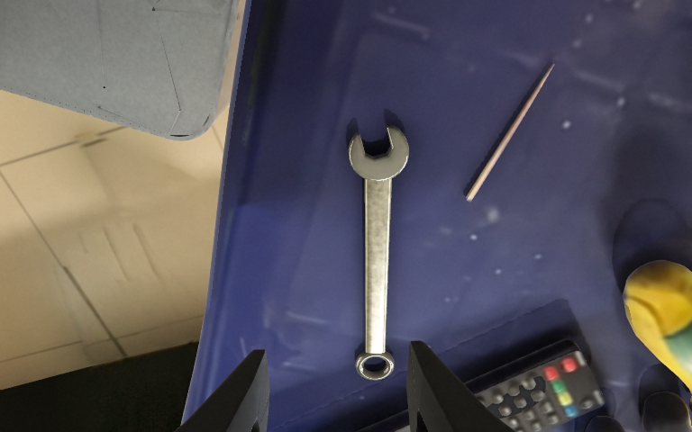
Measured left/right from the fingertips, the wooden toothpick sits 6 centimeters right.
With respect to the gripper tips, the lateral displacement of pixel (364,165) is 1 centimeter right.
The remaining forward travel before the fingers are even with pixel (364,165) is 9 centimeters.
